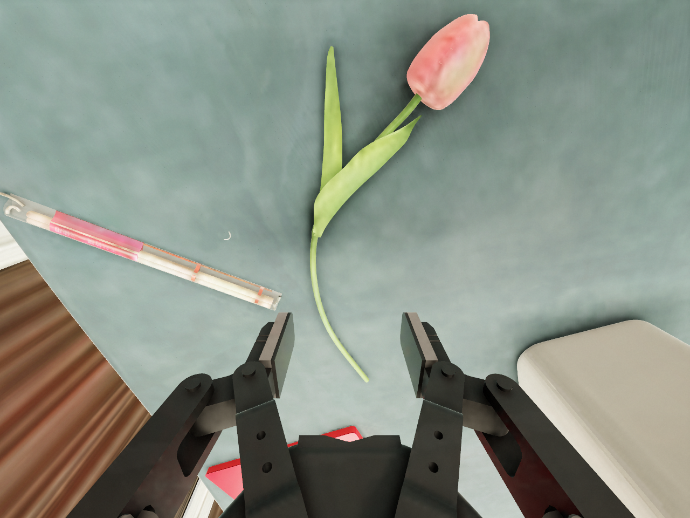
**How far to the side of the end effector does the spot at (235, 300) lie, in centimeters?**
Left 10.1 cm

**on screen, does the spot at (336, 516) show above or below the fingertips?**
Below

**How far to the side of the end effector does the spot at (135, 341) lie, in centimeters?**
Left 20.6 cm

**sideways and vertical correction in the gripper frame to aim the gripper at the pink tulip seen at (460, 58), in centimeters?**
Right 5.9 cm, then up 13.4 cm

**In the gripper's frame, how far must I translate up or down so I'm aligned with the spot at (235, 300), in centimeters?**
Down 3.7 cm

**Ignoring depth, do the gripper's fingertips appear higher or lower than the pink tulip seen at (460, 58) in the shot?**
Lower

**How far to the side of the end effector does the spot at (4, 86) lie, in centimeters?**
Left 22.0 cm

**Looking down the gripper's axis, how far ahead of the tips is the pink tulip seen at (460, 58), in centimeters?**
About 5.1 cm

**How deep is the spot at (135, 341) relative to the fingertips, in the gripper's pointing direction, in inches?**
About 3.4 in

